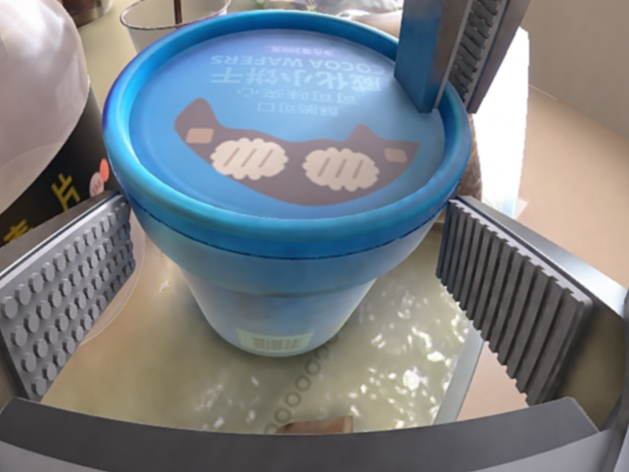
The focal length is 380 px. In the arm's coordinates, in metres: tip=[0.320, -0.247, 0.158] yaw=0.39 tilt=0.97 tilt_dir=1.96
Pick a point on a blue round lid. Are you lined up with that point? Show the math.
Blue round lid: pixel (310, 98)
Spot straight below the gripper: (281, 340)
Offset right in the picture ≈ 0.006 m
Offset up in the picture ≈ 0.036 m
Picture right, in the arm's axes = (cos(yaw), sin(yaw)) = (cos(0.39), sin(0.39)) = (0.925, 0.380)
Picture up, in the arm's axes = (-sin(yaw), cos(yaw)) = (-0.380, 0.925)
Move = offset right × picture right + offset up × picture up = 0.006 × (0.925, 0.380) + 0.036 × (-0.380, 0.925) = (-0.008, 0.036) m
New position = tip + move = (0.320, -0.247) + (-0.008, 0.036) = (0.312, -0.211) m
Length of the move = √((-0.008)² + 0.036²) = 0.037 m
Lined up (within 0.02 m)? 0.037 ≥ 0.02, so no
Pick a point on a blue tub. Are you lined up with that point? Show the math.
Blue tub: pixel (285, 310)
Spot straight below the gripper: (281, 340)
Offset right in the picture ≈ 0.001 m
Offset up in the picture ≈ -0.014 m (measured in the arm's xy plane; from this camera angle, the point appears above the landing spot)
Picture right, in the arm's axes = (cos(yaw), sin(yaw)) = (cos(0.39), sin(0.39)) = (0.925, 0.380)
Picture up, in the arm's axes = (-sin(yaw), cos(yaw)) = (-0.380, 0.925)
Move = offset right × picture right + offset up × picture up = 0.001 × (0.925, 0.380) + (-0.014) × (-0.380, 0.925) = (0.006, -0.013) m
New position = tip + move = (0.320, -0.247) + (0.006, -0.013) = (0.326, -0.260) m
Length of the move = √(0.006² + (-0.013)²) = 0.014 m
Lined up (within 0.02 m)? 0.014 < 0.02, so yes
